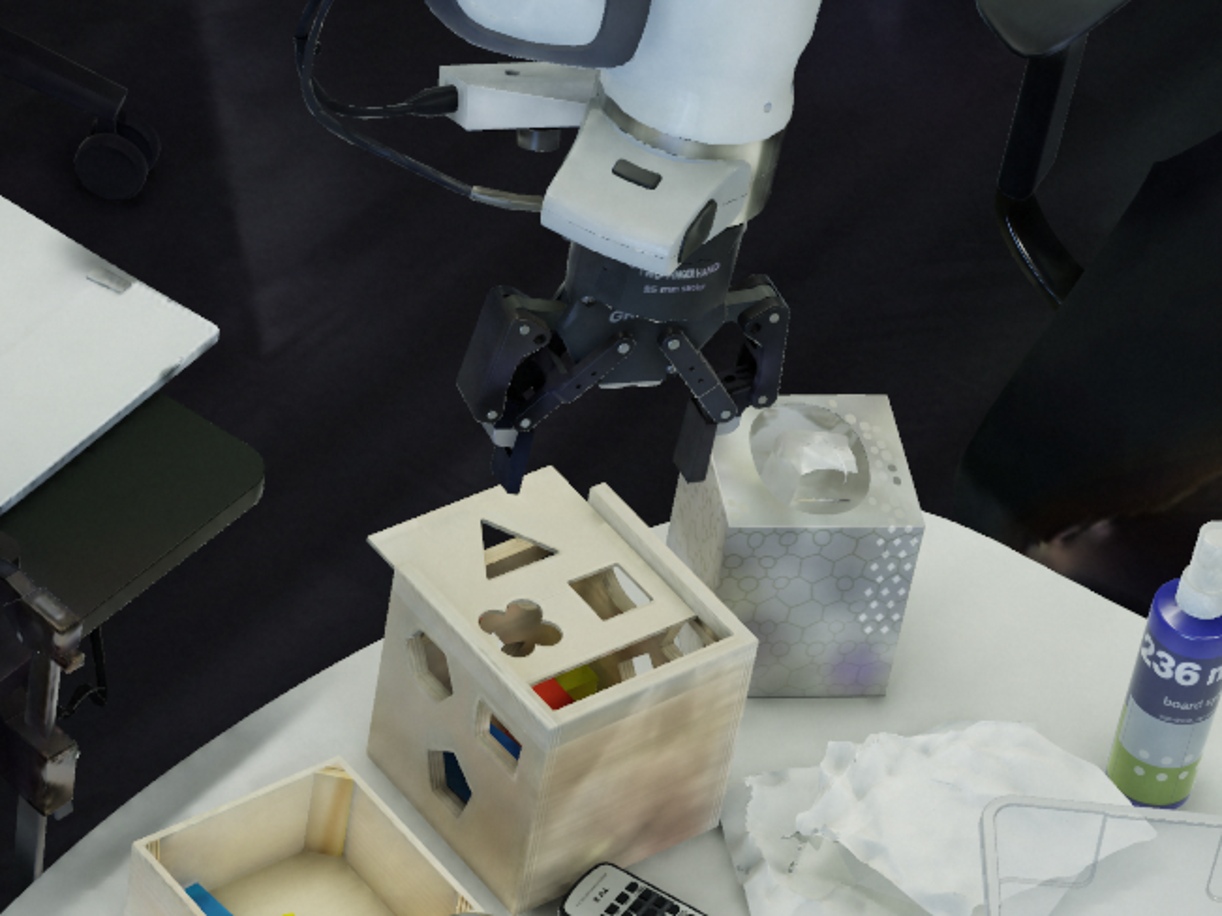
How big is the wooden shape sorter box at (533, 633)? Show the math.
Physical size ≈ 21.7 cm
Edge pixels: (472, 495), (636, 863)
Apparent size = √((636 - 472)² + (863 - 495)²) = 403 px
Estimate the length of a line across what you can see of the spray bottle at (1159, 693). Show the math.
Physical size ≈ 5.0 cm
Edge pixels: (1128, 684), (1216, 709)
Apparent size = √((1216 - 1128)² + (709 - 684)²) = 91 px
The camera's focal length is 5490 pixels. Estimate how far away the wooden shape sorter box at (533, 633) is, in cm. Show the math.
Depth = focal length · physical size / apparent size = 5490 · 21.7 / 403 = 295.6 cm
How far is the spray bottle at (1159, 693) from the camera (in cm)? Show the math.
Depth = focal length · physical size / apparent size = 5490 · 5.0 / 91 = 301.6 cm
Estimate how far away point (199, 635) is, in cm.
412.0
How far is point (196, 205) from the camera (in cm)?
448.5
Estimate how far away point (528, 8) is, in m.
2.341
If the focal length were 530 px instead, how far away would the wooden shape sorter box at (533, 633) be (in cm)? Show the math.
Depth = focal length · physical size / apparent size = 530 · 21.7 / 403 = 28.5 cm
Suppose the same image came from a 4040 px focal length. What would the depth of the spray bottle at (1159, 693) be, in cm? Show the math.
Depth = focal length · physical size / apparent size = 4040 · 5.0 / 91 = 222.0 cm
